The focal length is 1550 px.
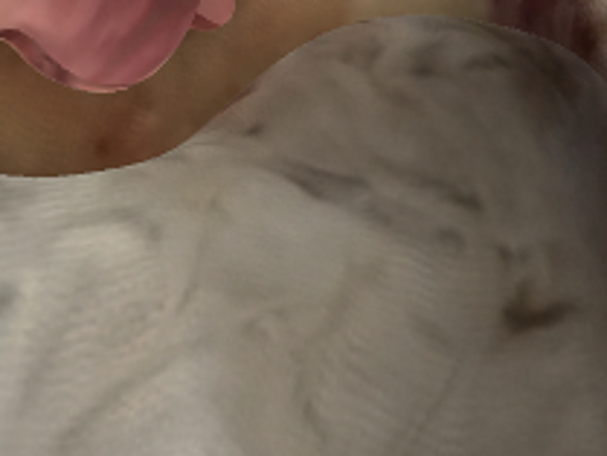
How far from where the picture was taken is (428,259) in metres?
0.40

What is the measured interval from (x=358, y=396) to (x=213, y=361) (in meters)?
0.04

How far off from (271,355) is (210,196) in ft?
0.13

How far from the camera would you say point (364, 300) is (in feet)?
1.26

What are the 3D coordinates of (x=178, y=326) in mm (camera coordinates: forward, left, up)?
(356, 28, -22)

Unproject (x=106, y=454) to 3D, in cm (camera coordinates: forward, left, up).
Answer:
(35.5, 4.4, -5.1)

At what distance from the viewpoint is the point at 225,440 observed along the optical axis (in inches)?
14.12

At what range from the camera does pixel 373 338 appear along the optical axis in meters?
0.38

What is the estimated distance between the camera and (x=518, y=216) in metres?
0.41

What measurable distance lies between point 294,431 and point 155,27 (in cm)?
10.5

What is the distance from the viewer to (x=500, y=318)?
0.40 meters

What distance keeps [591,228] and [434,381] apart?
0.07 metres

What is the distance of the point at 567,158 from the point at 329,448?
0.12 metres

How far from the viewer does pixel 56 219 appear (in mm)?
361

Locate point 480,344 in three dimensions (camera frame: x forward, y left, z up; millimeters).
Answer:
(400, -46, -30)

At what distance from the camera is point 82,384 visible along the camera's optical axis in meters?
0.36

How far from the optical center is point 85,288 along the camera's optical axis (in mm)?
358

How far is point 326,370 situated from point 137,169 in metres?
0.07
